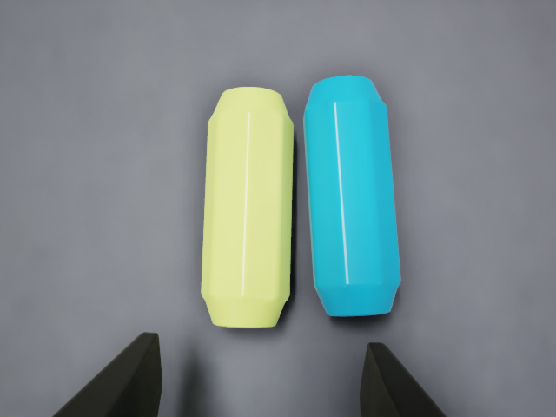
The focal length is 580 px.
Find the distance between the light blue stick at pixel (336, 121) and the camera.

12.1 cm

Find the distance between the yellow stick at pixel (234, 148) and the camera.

12.1 cm

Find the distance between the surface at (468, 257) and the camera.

13.7 cm

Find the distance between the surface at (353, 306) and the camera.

11.8 cm

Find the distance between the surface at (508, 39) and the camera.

14.4 cm

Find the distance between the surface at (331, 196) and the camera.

12.0 cm

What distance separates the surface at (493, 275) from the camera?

13.7 cm

